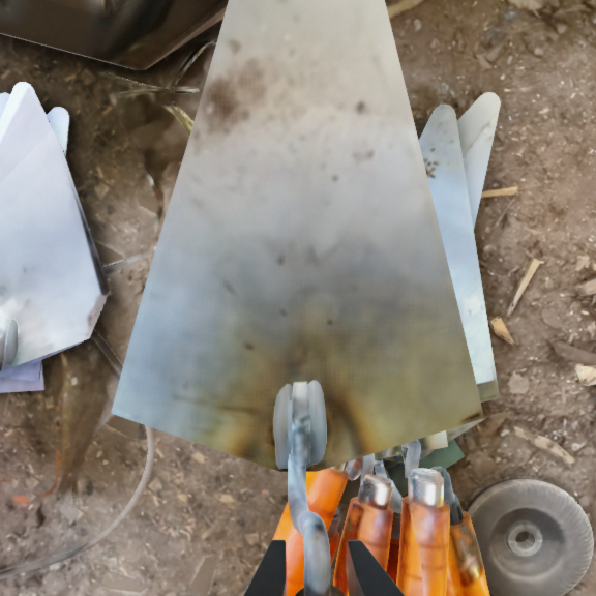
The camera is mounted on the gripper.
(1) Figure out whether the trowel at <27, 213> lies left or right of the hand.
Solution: Left
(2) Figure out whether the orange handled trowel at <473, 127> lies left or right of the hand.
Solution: Right
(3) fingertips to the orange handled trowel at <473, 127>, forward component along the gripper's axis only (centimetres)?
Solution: Roughly 19.1 centimetres
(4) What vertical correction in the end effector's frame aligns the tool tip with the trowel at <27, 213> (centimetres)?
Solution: Up 9.0 centimetres
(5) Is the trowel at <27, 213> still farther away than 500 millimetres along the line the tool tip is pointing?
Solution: No
